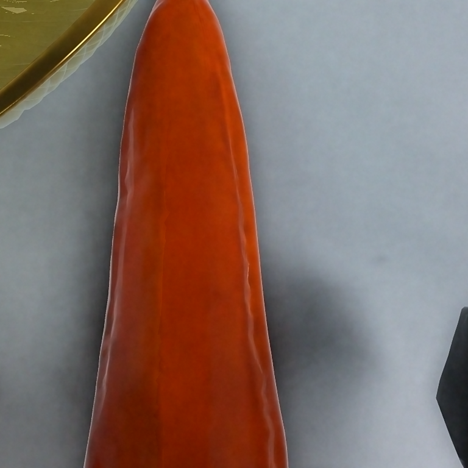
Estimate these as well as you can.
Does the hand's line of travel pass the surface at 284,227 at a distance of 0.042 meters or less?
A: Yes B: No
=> A: Yes
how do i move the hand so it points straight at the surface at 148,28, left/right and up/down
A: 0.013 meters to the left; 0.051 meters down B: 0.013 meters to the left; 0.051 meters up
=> B: 0.013 meters to the left; 0.051 meters up
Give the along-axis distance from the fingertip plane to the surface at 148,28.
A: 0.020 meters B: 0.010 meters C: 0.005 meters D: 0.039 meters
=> D: 0.039 meters
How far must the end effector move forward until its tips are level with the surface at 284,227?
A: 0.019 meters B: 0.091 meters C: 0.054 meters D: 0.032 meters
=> D: 0.032 meters
